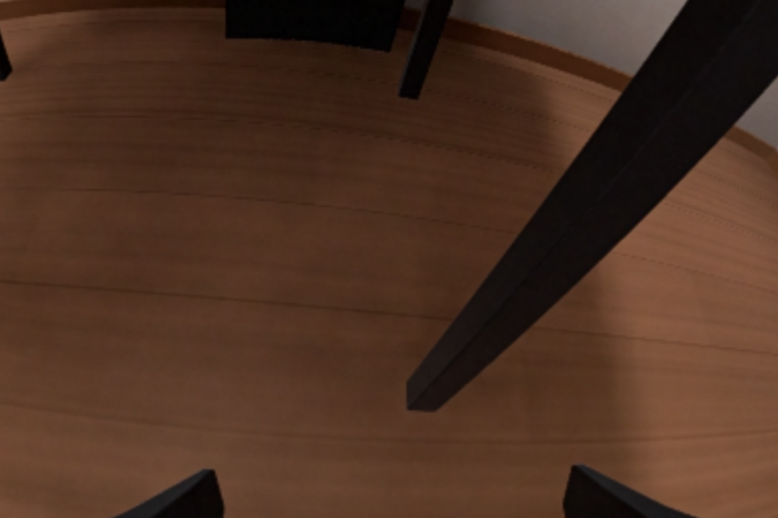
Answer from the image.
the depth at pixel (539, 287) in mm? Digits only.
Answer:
356
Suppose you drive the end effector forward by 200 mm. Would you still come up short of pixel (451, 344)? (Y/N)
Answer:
Y
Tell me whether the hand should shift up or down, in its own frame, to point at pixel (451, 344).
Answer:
down
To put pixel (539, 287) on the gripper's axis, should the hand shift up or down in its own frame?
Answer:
down
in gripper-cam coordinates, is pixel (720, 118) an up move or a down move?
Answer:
up
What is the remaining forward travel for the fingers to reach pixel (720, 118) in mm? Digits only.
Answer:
129
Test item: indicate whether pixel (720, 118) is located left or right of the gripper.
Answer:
right
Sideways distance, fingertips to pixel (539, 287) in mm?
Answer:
right 114
